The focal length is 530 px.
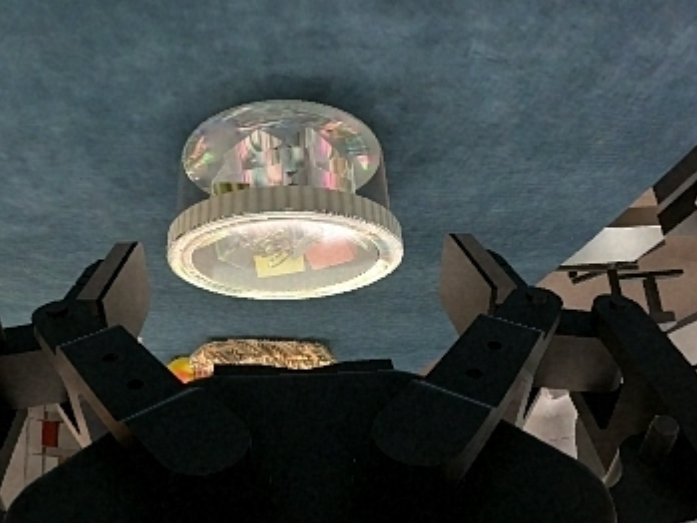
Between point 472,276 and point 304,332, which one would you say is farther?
point 304,332

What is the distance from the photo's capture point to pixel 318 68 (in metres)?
0.196

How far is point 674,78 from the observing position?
0.209 meters

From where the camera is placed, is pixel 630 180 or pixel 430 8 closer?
pixel 430 8

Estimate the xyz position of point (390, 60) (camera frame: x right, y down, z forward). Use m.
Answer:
(0.018, -0.078, 0.195)

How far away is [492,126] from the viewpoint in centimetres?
24.2

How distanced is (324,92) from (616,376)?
158 mm

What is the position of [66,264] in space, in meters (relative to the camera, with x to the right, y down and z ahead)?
(-0.214, 0.005, 0.363)

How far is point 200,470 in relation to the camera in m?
0.054

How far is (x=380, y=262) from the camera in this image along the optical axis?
246 millimetres

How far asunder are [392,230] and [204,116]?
0.311 ft

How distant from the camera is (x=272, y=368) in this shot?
0.291 feet

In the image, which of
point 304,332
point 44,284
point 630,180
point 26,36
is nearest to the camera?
point 26,36

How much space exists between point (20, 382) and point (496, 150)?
238 mm

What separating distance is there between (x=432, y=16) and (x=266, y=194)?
8.9 cm

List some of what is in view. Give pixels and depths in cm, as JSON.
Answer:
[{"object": "clear round jar", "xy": [276, 134], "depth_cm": 20.4}]

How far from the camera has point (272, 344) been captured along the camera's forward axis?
0.608 metres

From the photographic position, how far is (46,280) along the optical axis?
0.393 m
